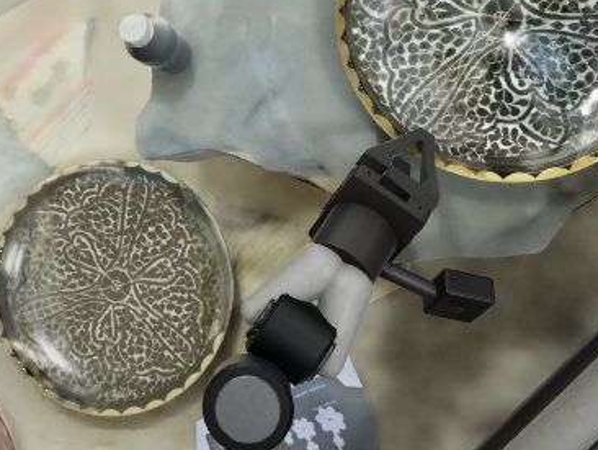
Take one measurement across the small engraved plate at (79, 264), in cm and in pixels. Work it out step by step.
True size ≈ 28.2 cm
Edges: (111, 159), (111, 417)
Apparent size = 417 - 159 = 258 px
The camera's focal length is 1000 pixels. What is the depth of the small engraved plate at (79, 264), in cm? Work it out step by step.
Distance = focal length * true size / apparent size = 1000 * 28.2 / 258 = 109.3 cm
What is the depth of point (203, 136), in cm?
94.2
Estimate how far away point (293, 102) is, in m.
0.90
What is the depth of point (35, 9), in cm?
124.1
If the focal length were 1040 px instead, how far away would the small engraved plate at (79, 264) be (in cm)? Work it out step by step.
Distance = focal length * true size / apparent size = 1040 * 28.2 / 258 = 113.7 cm
